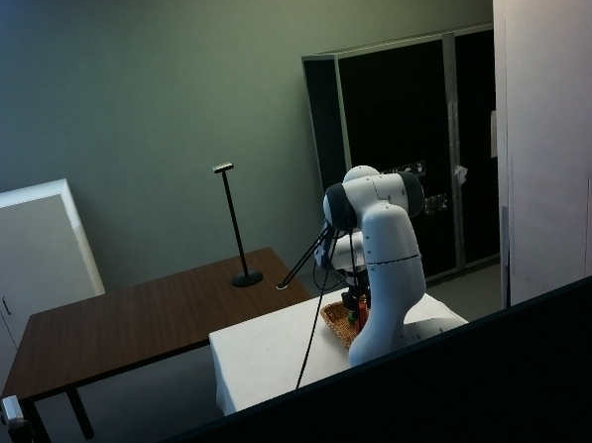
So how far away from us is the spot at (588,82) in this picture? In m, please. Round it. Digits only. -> 1.7
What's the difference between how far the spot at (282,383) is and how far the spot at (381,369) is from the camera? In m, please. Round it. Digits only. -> 1.0
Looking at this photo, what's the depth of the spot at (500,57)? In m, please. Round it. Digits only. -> 2.1
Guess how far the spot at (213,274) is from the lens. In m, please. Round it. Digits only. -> 2.5
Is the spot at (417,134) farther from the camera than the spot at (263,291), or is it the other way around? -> spot at (417,134)
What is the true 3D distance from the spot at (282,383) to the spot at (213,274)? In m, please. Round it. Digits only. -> 1.0
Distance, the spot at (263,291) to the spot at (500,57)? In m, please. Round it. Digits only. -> 1.4
